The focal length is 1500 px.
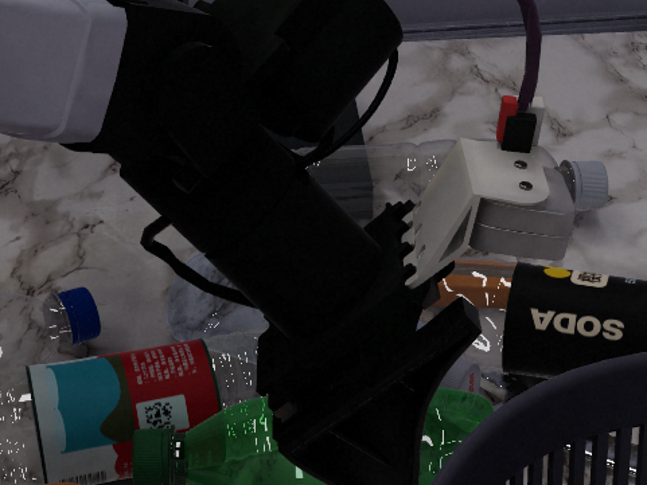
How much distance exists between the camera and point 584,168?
0.921 m

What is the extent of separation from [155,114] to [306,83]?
91 millimetres

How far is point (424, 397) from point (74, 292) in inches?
10.24

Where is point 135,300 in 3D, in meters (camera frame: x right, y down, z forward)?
(-0.112, 0.034, 0.889)

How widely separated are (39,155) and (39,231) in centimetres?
10.0

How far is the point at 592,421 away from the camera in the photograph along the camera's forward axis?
34.6cm

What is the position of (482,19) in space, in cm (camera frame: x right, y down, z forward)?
(13.2, -18.5, 124.5)

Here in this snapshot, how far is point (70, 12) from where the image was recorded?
50.8cm

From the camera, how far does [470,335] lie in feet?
2.024

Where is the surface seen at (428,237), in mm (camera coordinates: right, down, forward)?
(44, -2, 629)

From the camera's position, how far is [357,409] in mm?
631

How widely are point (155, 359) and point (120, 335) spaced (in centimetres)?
12.8

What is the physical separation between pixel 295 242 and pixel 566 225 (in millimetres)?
111

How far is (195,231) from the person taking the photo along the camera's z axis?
2.038ft

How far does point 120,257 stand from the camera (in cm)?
92.8

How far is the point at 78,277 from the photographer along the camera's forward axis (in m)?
0.911

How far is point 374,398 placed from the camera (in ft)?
2.063

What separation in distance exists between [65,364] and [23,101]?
253 millimetres
